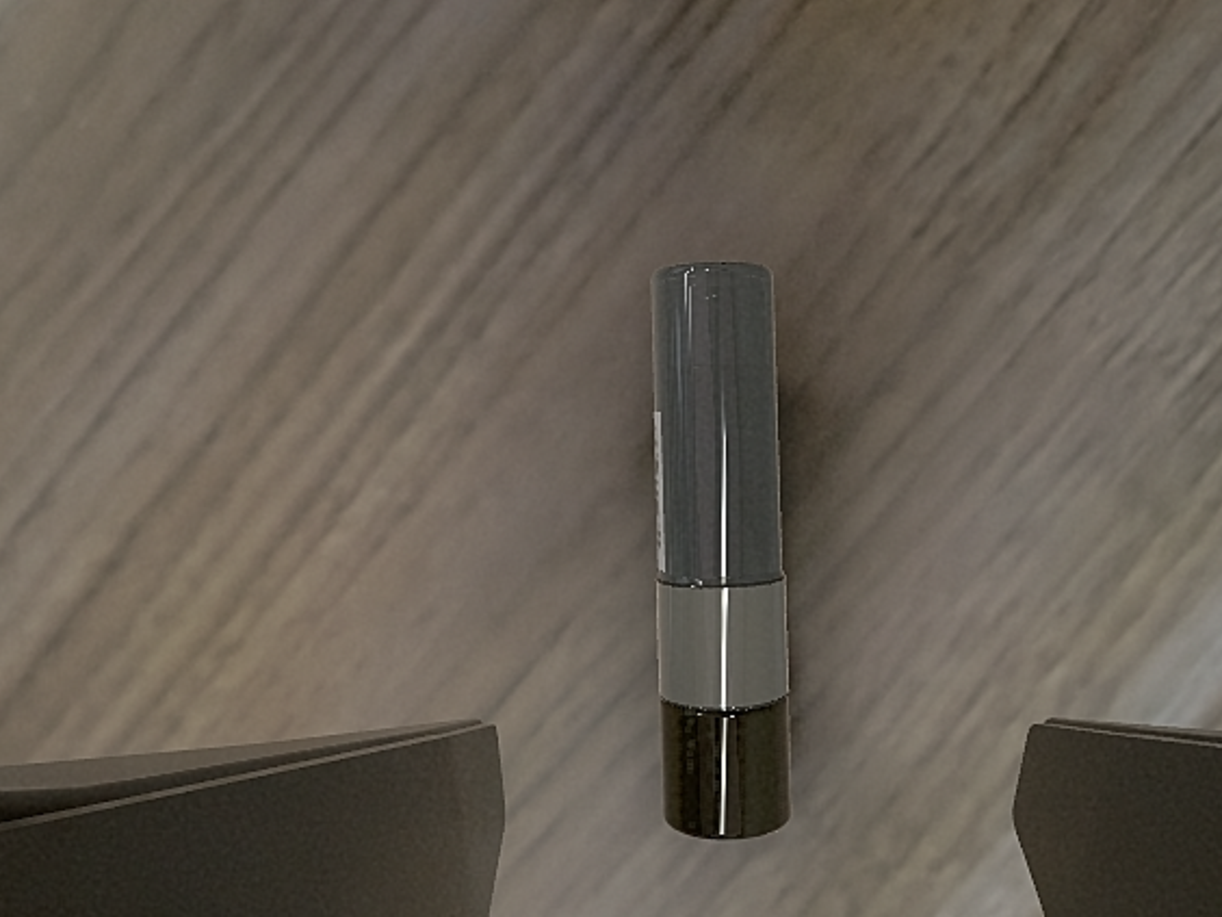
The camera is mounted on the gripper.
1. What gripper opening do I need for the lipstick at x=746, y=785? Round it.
2 cm
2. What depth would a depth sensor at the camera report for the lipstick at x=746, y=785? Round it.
14 cm
